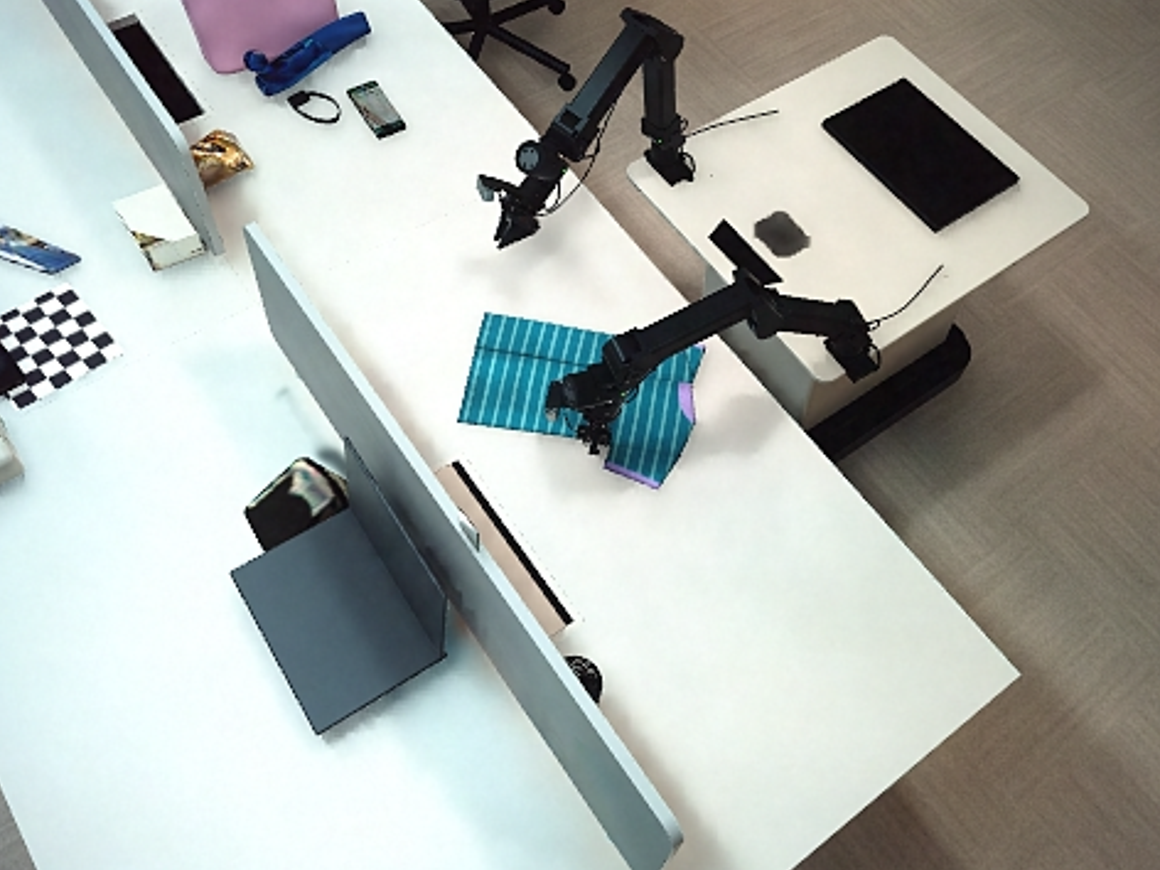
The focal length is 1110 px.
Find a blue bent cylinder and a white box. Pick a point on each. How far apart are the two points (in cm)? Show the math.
Blue bent cylinder: at (283, 70), depth: about 240.4 cm
White box: at (151, 219), depth: about 214.8 cm
Gap across the image: about 39.9 cm
Depth gap = 240.4 - 214.8 = 25.6 cm
Straight-line distance = sqrt(gap across the image^2 + depth gap^2) = sqrt(39.9^2 + 25.6^2) = 47.4 cm
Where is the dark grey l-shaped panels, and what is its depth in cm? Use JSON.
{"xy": [330, 645], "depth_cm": 175.9}
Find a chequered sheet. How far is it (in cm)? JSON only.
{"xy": [62, 350], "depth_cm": 204.7}
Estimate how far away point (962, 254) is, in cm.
235.6
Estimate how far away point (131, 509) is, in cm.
189.7
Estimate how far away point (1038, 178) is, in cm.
248.8
